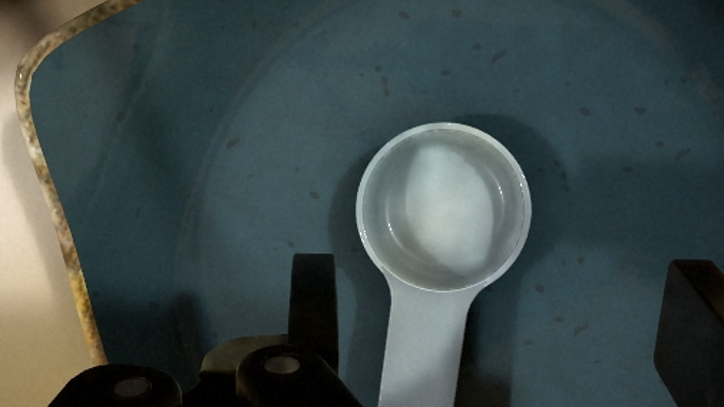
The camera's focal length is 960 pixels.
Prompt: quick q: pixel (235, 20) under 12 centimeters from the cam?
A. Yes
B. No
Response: B

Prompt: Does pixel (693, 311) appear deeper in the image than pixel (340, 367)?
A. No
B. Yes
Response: A

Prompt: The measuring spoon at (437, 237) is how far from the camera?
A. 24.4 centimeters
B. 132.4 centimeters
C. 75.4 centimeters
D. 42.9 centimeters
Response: A

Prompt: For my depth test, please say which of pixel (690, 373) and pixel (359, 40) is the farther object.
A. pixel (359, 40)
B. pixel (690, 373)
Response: A

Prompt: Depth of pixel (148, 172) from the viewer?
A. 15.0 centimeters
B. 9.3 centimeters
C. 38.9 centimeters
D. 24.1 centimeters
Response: D

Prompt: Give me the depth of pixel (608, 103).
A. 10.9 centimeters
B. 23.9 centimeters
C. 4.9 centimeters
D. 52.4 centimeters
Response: B

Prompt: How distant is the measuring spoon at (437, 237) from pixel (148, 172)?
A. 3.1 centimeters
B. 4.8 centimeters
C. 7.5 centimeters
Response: C

